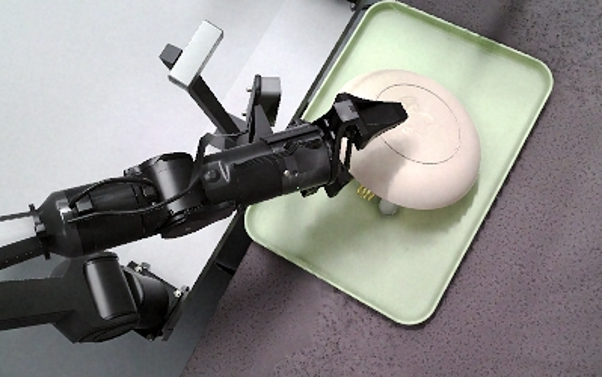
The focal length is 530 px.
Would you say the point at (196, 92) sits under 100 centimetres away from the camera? Yes.
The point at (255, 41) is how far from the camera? The point at (255, 41) lies at roughly 88.2 centimetres from the camera.
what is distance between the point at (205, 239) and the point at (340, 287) Taking depth into account, the point at (205, 239) and the point at (340, 287) are 25.4 centimetres apart.
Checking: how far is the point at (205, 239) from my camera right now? The estimated depth of the point at (205, 239) from the camera is 79.8 centimetres.
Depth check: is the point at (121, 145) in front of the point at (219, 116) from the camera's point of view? No.
